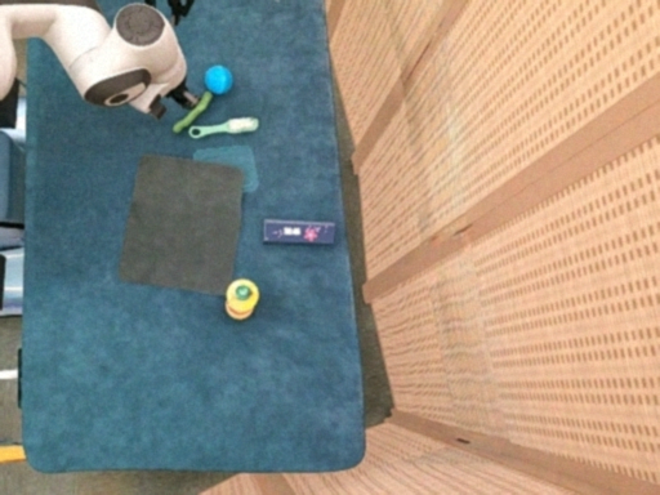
Input: Which is nearer in depth, the yellow dish soap bottle at column 239, row 307 or the dark gray mat at column 169, row 223?
Output: That would be the yellow dish soap bottle.
Input: From where this photo was taken, how far away is the dark blue box at column 288, row 231?
Output: 1.35 m.
Input: Range to the point at column 223, row 239?
Output: 1.35 m from the camera.
Input: Tell me the distance between the camera and the blue ball at column 217, row 74.
Output: Approximately 1.37 m.
Input: dist the clear blue plastic lid at column 217, row 156 to the point at column 420, row 353?
Output: Best guess: 0.77 m.
Input: What's the as-the-crow-flies distance from the yellow dish soap bottle at column 239, row 307 to the blue ball at column 217, row 74?
Output: approx 0.56 m
